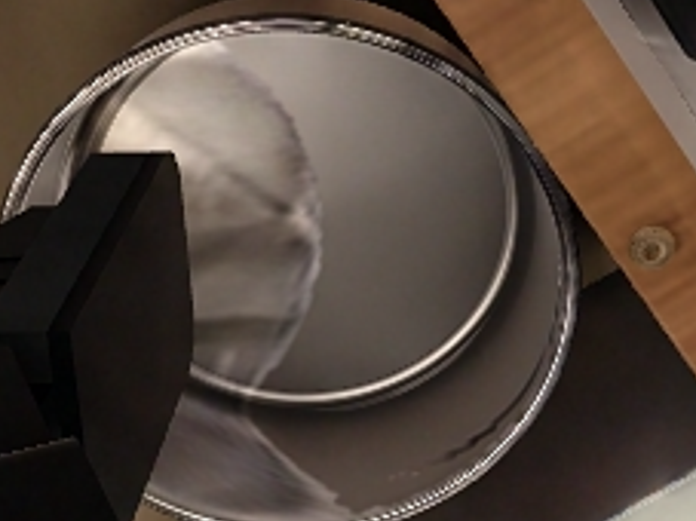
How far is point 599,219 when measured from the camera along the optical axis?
0.835ft

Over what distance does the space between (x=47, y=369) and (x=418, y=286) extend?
0.647 feet

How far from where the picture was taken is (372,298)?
0.317 m

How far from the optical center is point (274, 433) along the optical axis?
1.057 ft

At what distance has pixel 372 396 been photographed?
0.325 meters

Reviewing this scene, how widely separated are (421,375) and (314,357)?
0.020 m

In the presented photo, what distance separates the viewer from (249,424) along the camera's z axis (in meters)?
0.323

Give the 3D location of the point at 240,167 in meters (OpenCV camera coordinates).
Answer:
(-0.019, -0.017, 0.306)

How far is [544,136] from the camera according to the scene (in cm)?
24.9

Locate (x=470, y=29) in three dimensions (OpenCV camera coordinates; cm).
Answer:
(1.8, -3.3, 24.3)

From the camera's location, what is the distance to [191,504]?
29.9 centimetres

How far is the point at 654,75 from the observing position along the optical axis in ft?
0.769

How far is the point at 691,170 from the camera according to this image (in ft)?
0.821

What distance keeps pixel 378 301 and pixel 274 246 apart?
2.2cm

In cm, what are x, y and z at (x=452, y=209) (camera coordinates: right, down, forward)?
(1.9, -0.9, 30.9)
